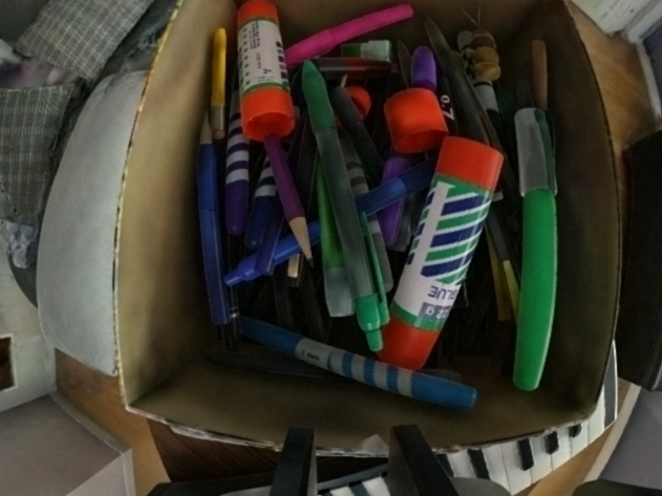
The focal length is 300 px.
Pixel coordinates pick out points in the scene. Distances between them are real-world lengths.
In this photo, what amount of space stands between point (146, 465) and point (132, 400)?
1.927 metres

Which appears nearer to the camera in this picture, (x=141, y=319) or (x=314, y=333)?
(x=141, y=319)

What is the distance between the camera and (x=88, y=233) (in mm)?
441

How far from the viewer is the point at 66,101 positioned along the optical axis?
0.630 m

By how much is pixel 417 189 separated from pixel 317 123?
0.171 feet

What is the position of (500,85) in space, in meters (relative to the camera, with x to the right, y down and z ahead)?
(0.130, -0.124, 0.179)

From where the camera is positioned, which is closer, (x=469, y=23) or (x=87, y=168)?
(x=469, y=23)

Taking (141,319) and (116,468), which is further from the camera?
(116,468)

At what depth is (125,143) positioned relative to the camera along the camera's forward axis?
480mm

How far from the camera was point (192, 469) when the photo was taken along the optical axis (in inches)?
7.70

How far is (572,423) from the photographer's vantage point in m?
0.077

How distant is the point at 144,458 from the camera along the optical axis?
1195 mm

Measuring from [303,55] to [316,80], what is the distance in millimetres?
51

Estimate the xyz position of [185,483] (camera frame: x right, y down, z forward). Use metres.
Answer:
(-0.125, 0.203, 0.178)

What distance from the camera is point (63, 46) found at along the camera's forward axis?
58.9 cm

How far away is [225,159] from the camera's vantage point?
143 mm

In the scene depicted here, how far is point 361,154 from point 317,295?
0.087 metres
